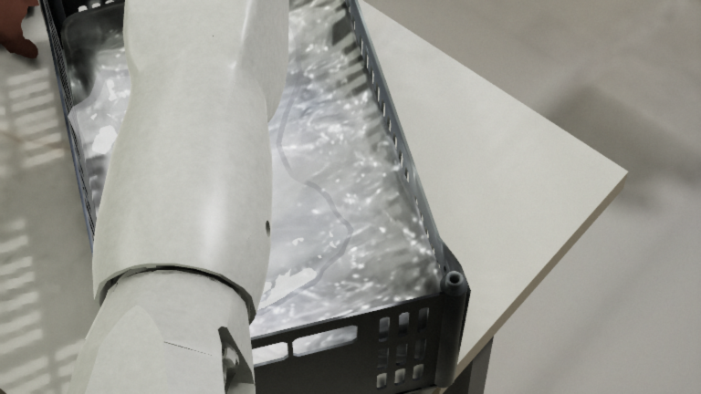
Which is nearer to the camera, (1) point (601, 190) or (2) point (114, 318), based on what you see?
(2) point (114, 318)

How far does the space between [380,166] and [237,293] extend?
16.51 inches

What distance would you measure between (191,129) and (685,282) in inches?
63.92

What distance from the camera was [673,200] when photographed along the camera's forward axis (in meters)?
2.430

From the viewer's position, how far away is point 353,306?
118.7cm

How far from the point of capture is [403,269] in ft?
3.889

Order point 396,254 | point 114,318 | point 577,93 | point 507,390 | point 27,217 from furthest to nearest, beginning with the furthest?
point 577,93, point 507,390, point 27,217, point 396,254, point 114,318

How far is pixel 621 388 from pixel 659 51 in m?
0.670

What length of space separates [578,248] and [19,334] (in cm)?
127.7

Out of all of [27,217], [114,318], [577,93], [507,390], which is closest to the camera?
[114,318]

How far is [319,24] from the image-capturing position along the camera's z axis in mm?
1335

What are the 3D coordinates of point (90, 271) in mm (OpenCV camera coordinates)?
(-238, 68, 1328)

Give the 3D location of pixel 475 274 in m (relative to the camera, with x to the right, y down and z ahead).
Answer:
(0.114, 0.071, 1.325)

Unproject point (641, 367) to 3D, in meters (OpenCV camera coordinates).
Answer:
(0.454, 0.266, 2.267)

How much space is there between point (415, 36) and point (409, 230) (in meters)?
0.329

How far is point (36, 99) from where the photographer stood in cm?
143.1

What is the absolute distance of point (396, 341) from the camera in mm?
1170

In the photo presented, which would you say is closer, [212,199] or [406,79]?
[212,199]

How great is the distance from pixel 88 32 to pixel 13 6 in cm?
14.0

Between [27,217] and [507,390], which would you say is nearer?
[27,217]

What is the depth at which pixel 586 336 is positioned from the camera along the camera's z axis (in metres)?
2.296

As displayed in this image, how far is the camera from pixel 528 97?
2.543 meters

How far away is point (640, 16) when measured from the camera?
263.8cm
